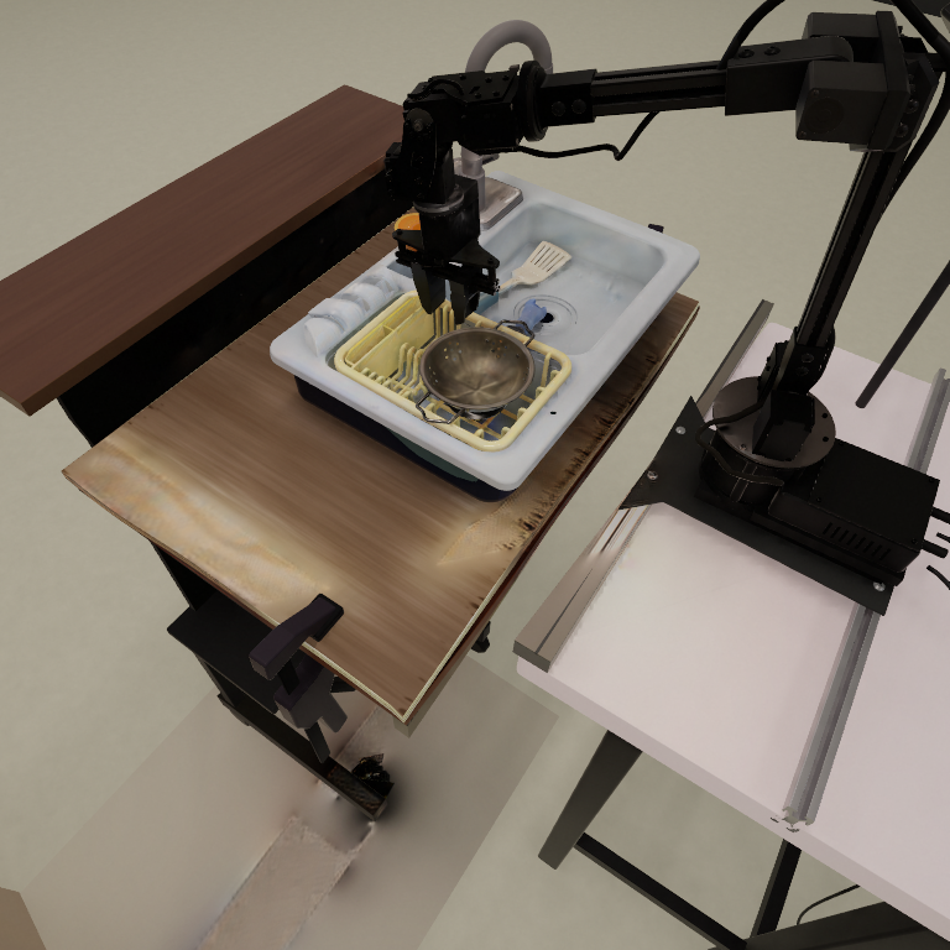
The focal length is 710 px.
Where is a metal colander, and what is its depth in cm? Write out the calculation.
Pixel: (479, 392)
Endpoints: (421, 378), (534, 364)
Size in pixels = sqrt((534 - 421)^2 + (378 - 364)^2) = 114 px
True size: about 10.0 cm
Depth = focal length * true size / size in pixels = 710 * 10.0 / 114 = 62.3 cm
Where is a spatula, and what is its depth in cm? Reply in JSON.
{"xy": [541, 265], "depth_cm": 82.2}
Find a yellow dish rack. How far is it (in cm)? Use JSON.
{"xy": [401, 329], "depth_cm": 66.7}
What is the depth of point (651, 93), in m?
0.45
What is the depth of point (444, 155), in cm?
51.6
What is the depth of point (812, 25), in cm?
42.2
